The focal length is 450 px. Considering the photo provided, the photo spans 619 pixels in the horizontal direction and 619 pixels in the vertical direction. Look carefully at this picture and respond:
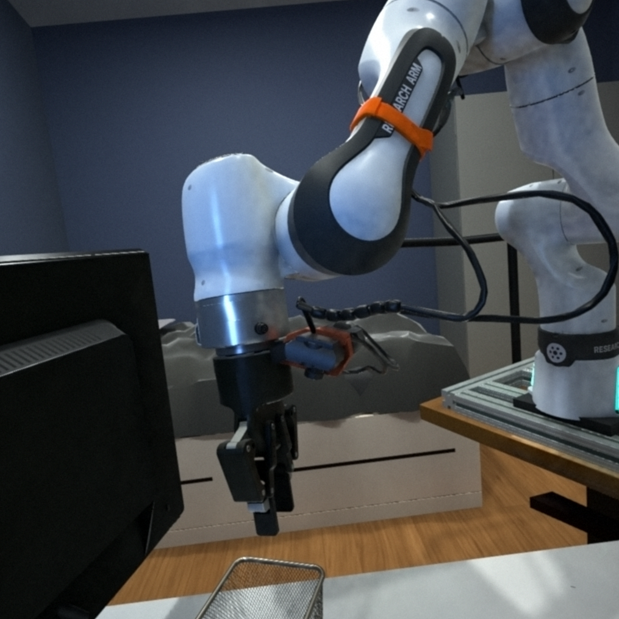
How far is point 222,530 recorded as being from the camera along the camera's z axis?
1.81m

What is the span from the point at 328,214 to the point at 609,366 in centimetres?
61.2

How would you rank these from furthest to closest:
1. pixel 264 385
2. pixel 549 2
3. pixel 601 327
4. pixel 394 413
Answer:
pixel 394 413
pixel 601 327
pixel 549 2
pixel 264 385

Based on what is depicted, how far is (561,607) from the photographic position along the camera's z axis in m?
0.49

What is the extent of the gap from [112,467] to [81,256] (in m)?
0.19

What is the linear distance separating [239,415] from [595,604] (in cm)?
44.6

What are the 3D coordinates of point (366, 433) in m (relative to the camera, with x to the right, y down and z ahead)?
(0.228, 0.495, 1.795)

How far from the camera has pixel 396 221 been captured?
14.20 inches

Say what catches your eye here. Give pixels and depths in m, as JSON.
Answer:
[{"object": "mesh pen holder", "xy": [285, 564], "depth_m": 0.447}]

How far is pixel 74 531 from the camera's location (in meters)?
0.35

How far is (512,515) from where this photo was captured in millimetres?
1793

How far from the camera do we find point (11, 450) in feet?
0.99

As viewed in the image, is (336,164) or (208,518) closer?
(336,164)

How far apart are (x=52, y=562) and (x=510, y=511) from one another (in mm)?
1899

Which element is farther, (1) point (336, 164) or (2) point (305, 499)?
(2) point (305, 499)

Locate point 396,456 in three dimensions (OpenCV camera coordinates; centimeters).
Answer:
(35.1, 59.1, 181.4)

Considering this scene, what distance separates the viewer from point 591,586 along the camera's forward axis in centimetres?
51.6

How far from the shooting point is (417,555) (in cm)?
162.4
